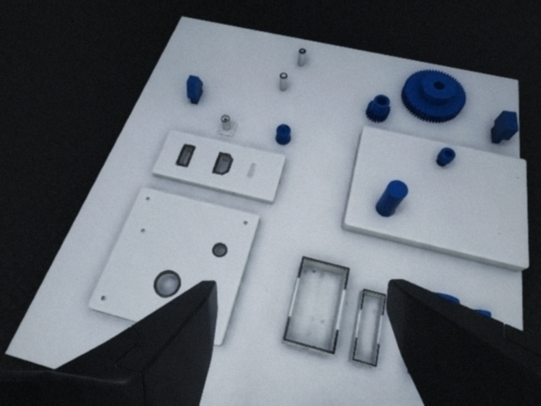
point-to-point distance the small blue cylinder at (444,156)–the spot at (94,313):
321 mm.
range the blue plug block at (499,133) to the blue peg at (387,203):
147 mm.
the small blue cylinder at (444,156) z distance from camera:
326 mm.
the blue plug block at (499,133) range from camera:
351 mm.
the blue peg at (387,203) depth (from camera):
299 mm.
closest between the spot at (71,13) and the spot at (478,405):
The spot at (478,405).
